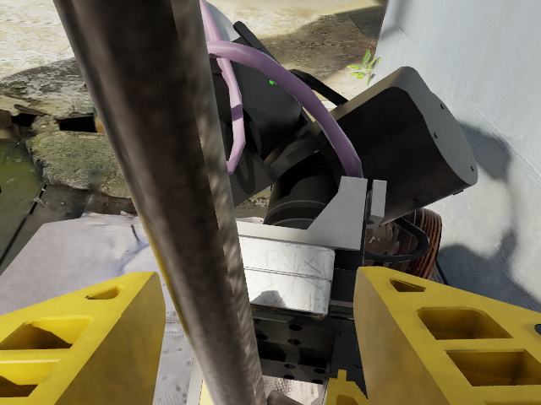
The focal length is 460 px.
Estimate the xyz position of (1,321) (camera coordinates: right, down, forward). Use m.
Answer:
(-0.043, 0.019, 0.074)

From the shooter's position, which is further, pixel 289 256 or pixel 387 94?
pixel 387 94

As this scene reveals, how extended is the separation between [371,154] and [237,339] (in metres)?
0.184

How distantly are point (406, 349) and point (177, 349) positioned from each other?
16.06 inches

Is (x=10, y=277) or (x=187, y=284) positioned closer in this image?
(x=187, y=284)

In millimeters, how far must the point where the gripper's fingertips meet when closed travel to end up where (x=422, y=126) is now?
156

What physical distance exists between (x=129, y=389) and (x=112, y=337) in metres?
0.014

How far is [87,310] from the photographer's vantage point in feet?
0.254

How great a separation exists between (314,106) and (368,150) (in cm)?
6.9

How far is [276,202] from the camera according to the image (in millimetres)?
279

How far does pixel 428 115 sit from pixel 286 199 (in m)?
0.093

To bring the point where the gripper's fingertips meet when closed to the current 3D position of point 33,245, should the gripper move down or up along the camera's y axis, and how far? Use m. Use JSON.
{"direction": "down", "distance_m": 0.031}

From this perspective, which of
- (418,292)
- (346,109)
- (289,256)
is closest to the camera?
(418,292)

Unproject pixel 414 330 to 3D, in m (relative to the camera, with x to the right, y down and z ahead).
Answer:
(0.021, 0.019, 0.069)

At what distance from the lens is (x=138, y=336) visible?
0.084 metres

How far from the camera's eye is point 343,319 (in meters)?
0.222

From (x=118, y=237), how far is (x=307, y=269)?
447mm

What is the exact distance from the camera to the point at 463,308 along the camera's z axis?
0.076 metres

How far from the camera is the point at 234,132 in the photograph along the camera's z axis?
0.787ft

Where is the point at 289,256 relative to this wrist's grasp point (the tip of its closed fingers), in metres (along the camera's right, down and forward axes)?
(0.009, 0.000, 0.060)

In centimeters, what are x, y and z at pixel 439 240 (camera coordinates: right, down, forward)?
(17.0, 3.9, 46.3)

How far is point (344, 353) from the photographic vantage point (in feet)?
0.665

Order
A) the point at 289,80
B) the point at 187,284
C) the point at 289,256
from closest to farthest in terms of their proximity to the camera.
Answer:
the point at 187,284
the point at 289,256
the point at 289,80

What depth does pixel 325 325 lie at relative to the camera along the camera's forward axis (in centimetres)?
21.0

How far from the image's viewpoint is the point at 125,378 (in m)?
0.077

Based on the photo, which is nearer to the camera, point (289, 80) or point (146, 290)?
point (146, 290)

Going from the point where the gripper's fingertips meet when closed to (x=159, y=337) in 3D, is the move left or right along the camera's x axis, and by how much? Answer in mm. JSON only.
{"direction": "left", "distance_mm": 21}
